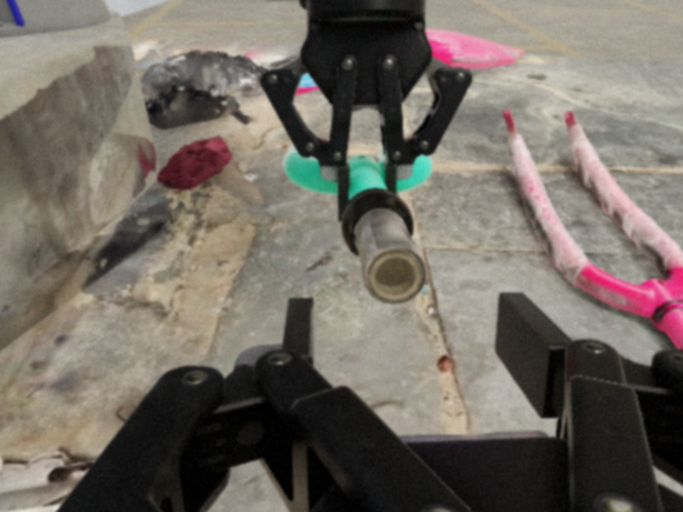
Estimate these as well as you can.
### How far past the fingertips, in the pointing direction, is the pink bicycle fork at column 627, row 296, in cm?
Looks like 25.2 cm.

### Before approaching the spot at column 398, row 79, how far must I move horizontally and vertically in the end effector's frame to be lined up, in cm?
The gripper should go 2.2 cm right and 8.2 cm up.

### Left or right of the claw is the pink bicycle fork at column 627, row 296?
Right!

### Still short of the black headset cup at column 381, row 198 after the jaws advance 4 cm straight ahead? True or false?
True

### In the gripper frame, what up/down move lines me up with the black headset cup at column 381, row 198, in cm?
Go 2.2 cm up.

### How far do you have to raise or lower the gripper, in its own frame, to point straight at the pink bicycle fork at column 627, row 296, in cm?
It's 10.6 cm down in the gripper's frame.

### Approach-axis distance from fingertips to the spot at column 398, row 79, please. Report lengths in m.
The spot at column 398, row 79: 0.161 m.

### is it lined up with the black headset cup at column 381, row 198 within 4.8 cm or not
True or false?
True

